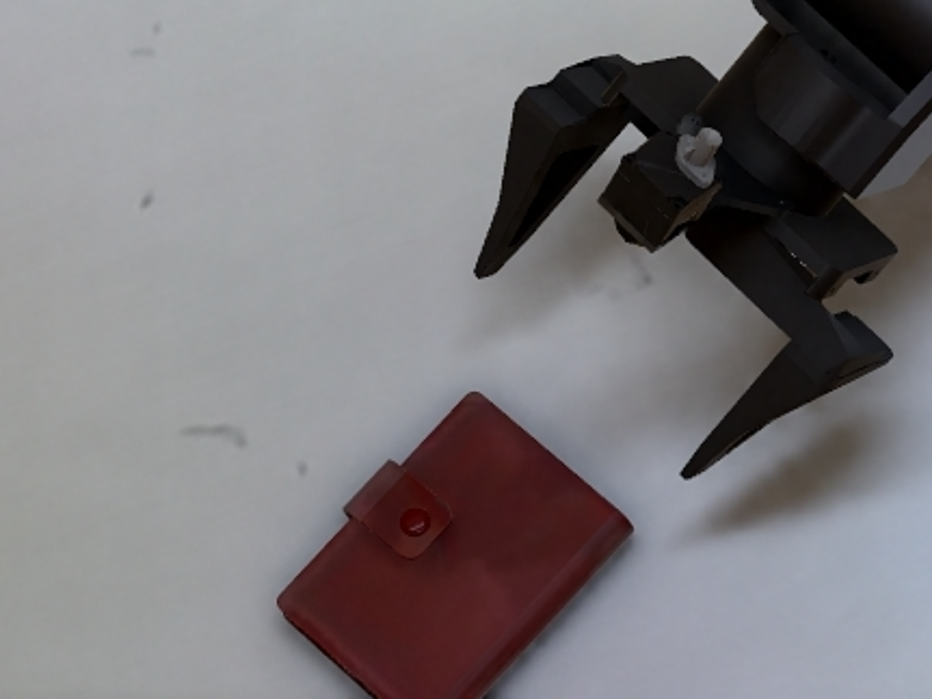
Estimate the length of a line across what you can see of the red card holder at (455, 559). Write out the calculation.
True size ≈ 10.9 cm
Edges: (346, 674), (550, 452)
Apparent size = sqrt((550 - 346)^2 + (674 - 452)^2) = 301 px
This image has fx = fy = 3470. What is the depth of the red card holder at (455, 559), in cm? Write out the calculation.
Depth = focal length * true size / apparent size = 3470 * 10.9 / 301 = 125.7 cm
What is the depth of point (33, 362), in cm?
130.9
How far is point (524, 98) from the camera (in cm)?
118.1
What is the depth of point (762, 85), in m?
1.139
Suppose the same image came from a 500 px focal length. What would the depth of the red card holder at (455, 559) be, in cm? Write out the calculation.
Depth = focal length * true size / apparent size = 500 * 10.9 / 301 = 18.1 cm
